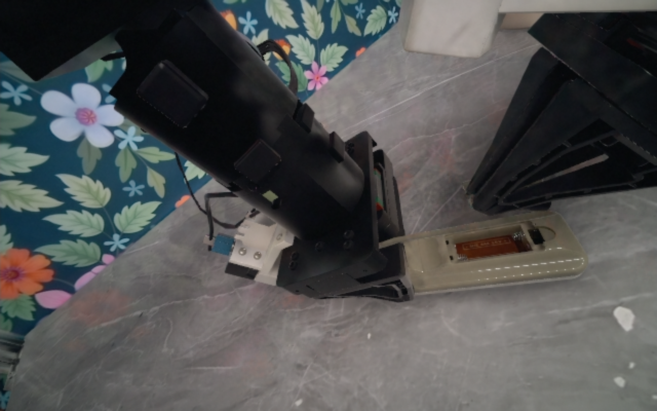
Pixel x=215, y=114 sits one hundred millimetres from the camera.
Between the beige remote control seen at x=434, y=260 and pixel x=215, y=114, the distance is one hundred seventy-four millimetres.
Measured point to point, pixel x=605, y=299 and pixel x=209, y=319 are three hundred twenty-four millimetres apart.
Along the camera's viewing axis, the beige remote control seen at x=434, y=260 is one hundred ninety-nine millimetres out.
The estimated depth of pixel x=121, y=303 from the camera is three hundred sixty-six millimetres.
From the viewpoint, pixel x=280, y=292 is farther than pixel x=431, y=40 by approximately one hundred seventy-eight millimetres.
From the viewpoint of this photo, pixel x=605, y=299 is one hundred sixty-four millimetres away.
